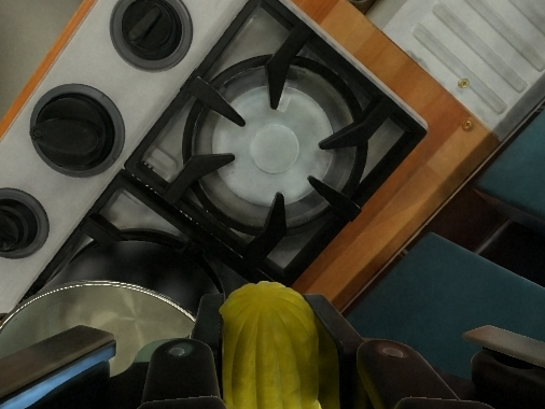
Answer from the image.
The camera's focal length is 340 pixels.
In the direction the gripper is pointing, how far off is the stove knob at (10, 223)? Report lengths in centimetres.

11cm along the approach axis.

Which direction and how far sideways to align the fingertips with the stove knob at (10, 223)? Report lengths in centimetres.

Maybe 15cm left.

